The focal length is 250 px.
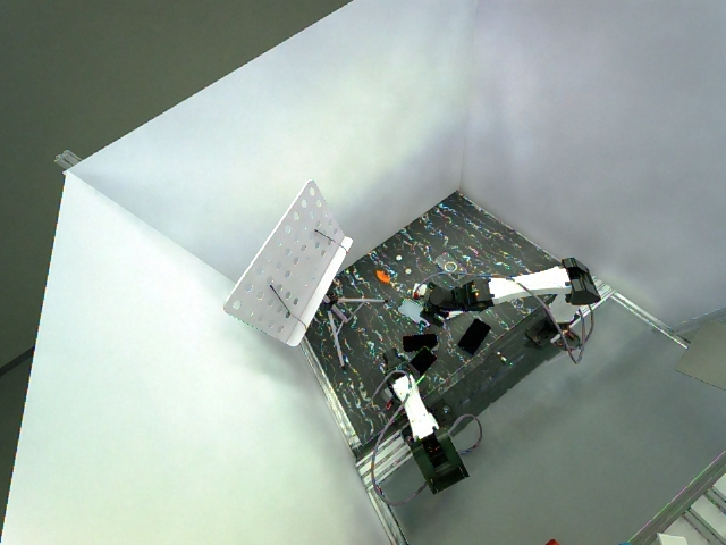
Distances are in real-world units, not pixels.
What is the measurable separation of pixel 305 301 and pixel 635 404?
111.2 centimetres

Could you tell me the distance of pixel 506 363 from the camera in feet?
3.169

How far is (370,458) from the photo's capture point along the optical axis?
93.9 cm

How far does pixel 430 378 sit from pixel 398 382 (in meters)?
0.333

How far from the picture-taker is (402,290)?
47.72 inches

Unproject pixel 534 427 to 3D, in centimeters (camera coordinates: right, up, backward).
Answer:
(58.0, -52.2, -85.6)

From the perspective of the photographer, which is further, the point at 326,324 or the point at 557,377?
the point at 326,324

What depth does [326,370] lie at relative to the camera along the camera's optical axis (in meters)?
1.117

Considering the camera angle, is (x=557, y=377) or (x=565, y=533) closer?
(x=565, y=533)

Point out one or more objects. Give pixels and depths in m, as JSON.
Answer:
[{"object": "blue phone case", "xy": [413, 315], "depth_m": 1.136}, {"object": "black phone", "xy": [414, 345], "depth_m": 1.067}, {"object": "pale lilac music stand", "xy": [312, 266], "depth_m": 0.765}]

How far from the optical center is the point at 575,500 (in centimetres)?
75.4

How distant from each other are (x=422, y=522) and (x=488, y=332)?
67.7 centimetres

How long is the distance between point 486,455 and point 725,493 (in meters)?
0.623

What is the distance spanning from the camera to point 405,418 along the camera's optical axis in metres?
0.979

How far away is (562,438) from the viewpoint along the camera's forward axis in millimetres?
826

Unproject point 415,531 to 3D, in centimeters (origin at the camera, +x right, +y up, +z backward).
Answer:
(16.8, -82.3, -80.6)

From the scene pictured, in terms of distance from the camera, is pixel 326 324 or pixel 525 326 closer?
pixel 525 326

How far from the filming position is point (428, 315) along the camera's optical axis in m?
0.872
